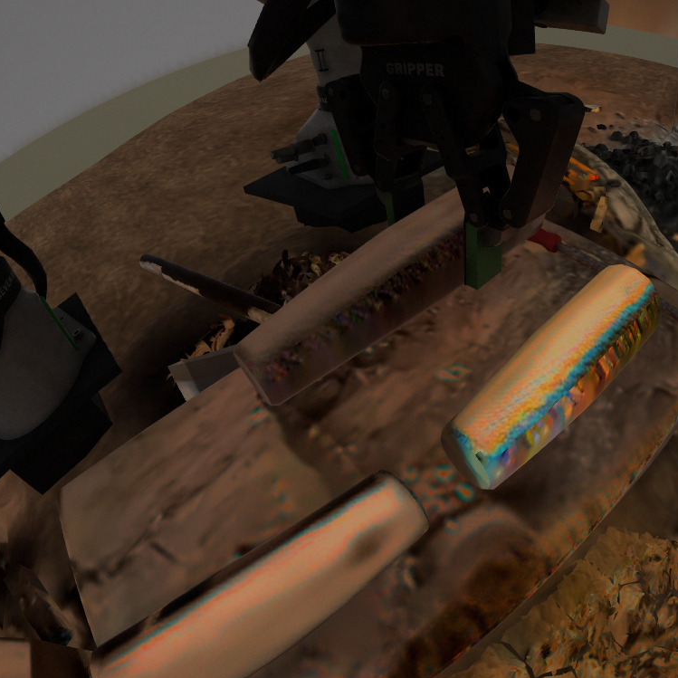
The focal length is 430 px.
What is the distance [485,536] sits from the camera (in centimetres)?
16.5

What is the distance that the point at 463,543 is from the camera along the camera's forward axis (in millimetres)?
165

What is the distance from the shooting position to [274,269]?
1.725 ft

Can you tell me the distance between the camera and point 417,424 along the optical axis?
0.710 feet

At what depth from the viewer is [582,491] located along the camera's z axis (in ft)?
0.552

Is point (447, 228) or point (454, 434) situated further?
point (447, 228)

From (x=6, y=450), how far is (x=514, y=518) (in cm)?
45.2

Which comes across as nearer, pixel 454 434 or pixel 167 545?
pixel 454 434

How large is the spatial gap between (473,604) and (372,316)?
0.133 metres

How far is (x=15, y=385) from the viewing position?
32.7cm

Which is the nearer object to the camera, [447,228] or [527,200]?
[527,200]

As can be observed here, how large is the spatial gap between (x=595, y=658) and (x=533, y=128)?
12.42 inches

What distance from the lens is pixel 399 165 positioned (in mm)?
226

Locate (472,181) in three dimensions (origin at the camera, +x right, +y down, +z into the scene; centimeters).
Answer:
(5.7, -6.9, 17.1)

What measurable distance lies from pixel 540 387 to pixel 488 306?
11.2 centimetres

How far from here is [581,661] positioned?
193 millimetres

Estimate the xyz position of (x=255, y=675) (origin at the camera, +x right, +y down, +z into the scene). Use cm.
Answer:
(-3.7, 14.0, 13.7)
